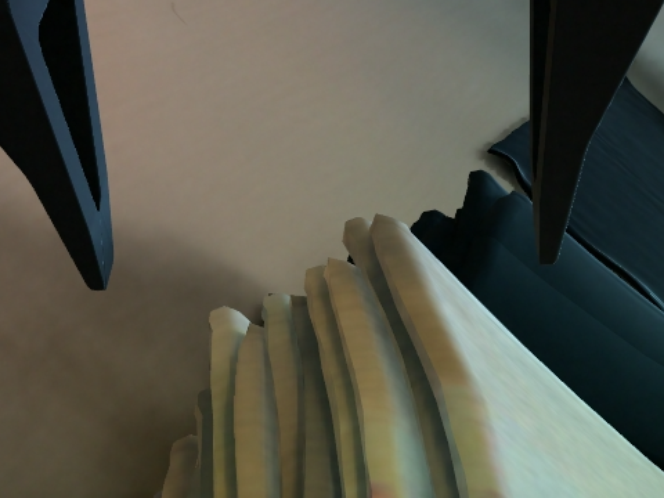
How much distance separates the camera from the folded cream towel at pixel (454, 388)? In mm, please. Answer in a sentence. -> The z-distance from the camera to the folded cream towel at pixel (454, 388) is 354 millimetres.
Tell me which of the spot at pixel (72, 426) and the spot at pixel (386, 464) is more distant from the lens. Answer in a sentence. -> Measured from the camera, the farther of the spot at pixel (72, 426) and the spot at pixel (386, 464) is the spot at pixel (72, 426).
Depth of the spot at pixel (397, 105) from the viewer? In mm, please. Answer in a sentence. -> The spot at pixel (397, 105) lies at roughly 872 millimetres from the camera.
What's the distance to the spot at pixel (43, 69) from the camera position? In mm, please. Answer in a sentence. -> The distance from the camera to the spot at pixel (43, 69) comes out to 333 millimetres.
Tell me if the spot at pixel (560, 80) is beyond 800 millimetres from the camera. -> no
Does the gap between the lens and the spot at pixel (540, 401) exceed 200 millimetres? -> yes
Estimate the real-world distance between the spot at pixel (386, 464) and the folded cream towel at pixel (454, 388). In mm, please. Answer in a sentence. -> Measured in 3D, the distance from the spot at pixel (386, 464) to the folded cream towel at pixel (454, 388) is 24 millimetres.
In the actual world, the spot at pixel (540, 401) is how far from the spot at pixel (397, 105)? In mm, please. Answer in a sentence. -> As the crow flies, the spot at pixel (540, 401) to the spot at pixel (397, 105) is 490 millimetres.
